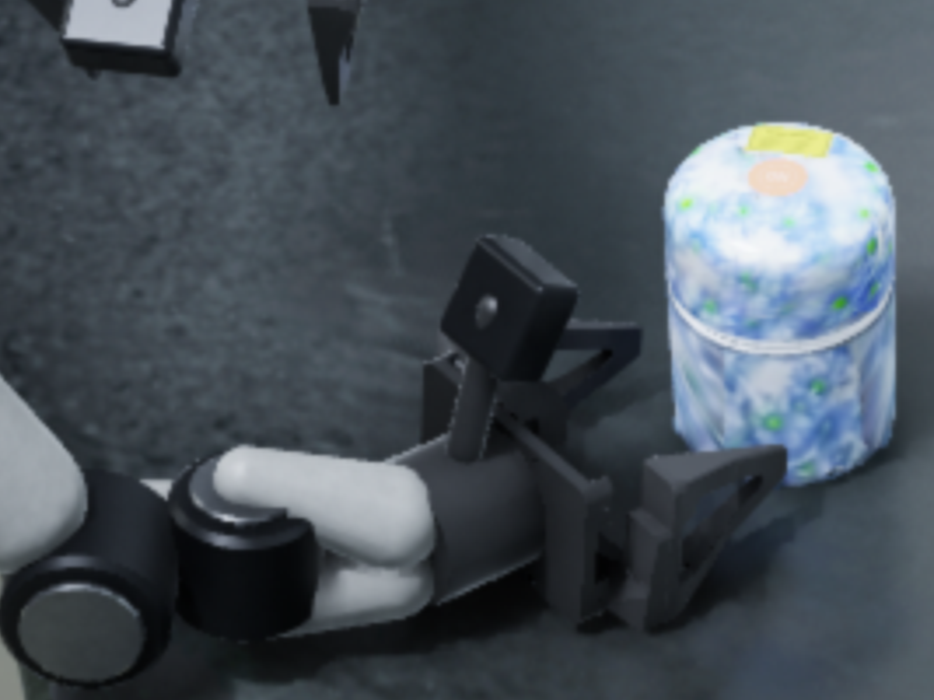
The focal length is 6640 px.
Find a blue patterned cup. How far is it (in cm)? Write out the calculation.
Location: (760, 404)
Endpoints: (675, 392), (894, 382)
Size in pixels = √((894 - 675)² + (392 - 382)²) = 219 px
Real size ≈ 8.5 cm
Distance = focal length · real size / size in pixels = 6640 · 8.5 / 219 = 257.7 cm
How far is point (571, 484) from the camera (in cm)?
247.6
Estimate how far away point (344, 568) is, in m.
2.480
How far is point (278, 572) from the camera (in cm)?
245.6
